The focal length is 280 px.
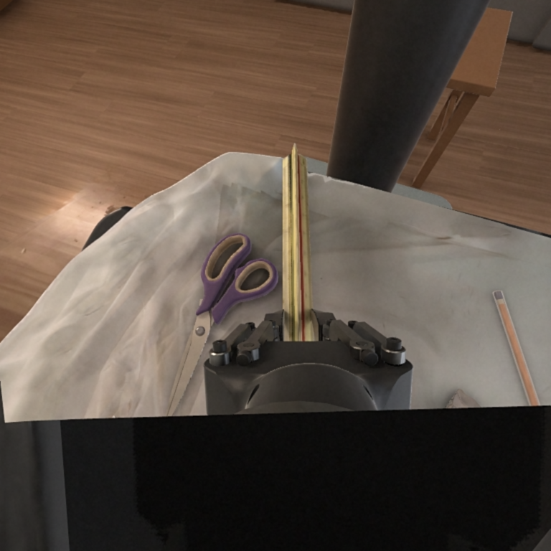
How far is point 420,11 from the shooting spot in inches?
9.90

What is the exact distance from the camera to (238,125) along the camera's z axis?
1.37 meters

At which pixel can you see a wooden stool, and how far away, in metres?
(476, 79), 0.765 metres

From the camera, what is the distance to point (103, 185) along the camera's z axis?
128.2 cm

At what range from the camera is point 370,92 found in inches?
13.13

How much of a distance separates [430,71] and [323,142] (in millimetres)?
1077

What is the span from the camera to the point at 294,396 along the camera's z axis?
0.08 meters

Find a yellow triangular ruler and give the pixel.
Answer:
(300, 287)

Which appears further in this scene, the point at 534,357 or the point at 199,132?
the point at 199,132

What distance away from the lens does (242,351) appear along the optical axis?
0.13 metres

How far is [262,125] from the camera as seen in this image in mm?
1358

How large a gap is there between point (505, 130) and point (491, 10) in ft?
1.85

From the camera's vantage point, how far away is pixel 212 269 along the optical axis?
0.993ft

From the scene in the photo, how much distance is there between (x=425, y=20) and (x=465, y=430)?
14.19 inches

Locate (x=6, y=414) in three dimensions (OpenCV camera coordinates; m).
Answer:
(-0.243, 0.125, 0.257)

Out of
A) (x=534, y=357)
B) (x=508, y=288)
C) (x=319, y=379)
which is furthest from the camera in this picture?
(x=508, y=288)

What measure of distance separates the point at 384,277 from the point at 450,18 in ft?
0.79

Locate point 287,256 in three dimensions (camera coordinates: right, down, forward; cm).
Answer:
(1.1, -1.7, 25.8)

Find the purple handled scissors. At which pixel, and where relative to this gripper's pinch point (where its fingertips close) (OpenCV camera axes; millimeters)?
(198, 332), offset (-93, 23, 29)

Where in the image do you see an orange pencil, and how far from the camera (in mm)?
(516, 354), 253 mm

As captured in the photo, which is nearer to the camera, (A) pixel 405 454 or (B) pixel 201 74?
(A) pixel 405 454
